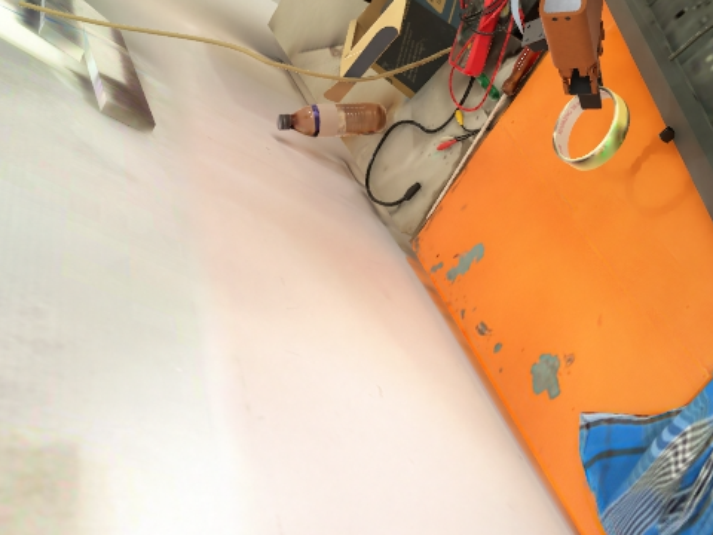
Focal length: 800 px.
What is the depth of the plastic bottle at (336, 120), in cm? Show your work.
Physical size: about 17.6 cm
Opposite edges: (289, 122), (386, 118)
Size in the image = sqrt((386 - 289)^2 + (122 - 118)^2) = 97 px
Distance = focal length * physical size / size in the image = 800 * 17.6 / 97 = 145.2 cm
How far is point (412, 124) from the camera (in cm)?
139.4
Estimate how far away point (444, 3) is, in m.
1.33
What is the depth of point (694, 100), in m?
0.82
